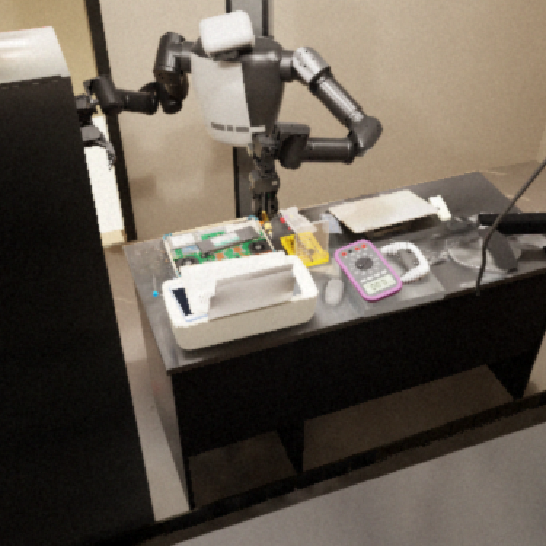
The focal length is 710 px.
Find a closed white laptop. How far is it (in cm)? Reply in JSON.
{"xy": [409, 210], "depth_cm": 249.1}
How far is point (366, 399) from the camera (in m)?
2.467
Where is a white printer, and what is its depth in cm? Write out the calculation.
Location: (245, 313)
Opposite edges: (168, 317), (315, 284)
Size in pixels = sqrt((315 - 168)^2 + (317 - 284)^2) = 151 px
Physical size: about 43.3 cm
Distance = focal length * physical size / size in pixels = 710 * 43.3 / 151 = 203.6 cm
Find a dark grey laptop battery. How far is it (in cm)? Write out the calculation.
Location: (207, 246)
Opposite edges: (199, 249), (257, 231)
Size in pixels = sqrt((257 - 199)^2 + (249 - 231)^2) = 61 px
Physical size: about 21.3 cm
Distance = focal length * physical size / size in pixels = 710 * 21.3 / 61 = 247.9 cm
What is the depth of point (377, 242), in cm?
244.2
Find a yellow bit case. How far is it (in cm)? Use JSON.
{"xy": [316, 254], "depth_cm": 232.5}
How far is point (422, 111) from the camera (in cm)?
379.0
